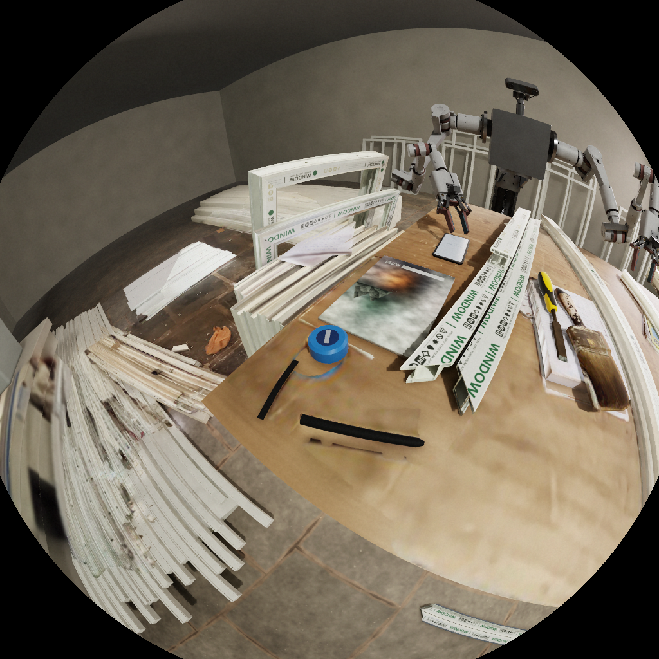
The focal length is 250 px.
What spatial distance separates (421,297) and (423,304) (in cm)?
2.3

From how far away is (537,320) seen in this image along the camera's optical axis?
0.372m

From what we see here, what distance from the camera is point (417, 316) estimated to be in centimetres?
41.1

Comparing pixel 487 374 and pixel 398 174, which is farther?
pixel 398 174

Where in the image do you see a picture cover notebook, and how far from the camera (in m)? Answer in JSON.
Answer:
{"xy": [383, 311], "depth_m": 0.425}

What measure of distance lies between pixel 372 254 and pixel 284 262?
0.727ft

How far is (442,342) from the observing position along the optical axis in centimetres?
32.1

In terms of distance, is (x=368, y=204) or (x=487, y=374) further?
(x=368, y=204)

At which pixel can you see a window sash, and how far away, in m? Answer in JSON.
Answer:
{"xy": [263, 246], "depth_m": 0.566}

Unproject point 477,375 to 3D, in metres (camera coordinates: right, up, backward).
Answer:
(0.189, -0.059, -0.277)

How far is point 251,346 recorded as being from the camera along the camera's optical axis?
0.553 meters

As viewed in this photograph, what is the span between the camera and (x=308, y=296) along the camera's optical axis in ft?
1.613

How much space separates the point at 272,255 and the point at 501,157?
3.468 ft

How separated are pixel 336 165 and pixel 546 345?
2.121 ft

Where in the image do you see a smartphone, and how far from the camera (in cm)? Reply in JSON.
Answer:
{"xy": [445, 248], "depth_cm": 59.0}

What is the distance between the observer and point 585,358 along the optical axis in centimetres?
25.9

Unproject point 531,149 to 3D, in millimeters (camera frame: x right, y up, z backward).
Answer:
(857, 762, -599)

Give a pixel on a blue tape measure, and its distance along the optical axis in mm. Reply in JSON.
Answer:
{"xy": [331, 344], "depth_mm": 350}

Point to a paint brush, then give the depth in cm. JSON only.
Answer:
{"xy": [604, 378], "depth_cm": 22.4}

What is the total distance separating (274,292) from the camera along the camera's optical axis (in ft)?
1.689

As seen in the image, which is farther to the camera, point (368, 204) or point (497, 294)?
point (368, 204)

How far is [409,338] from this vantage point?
0.376 meters
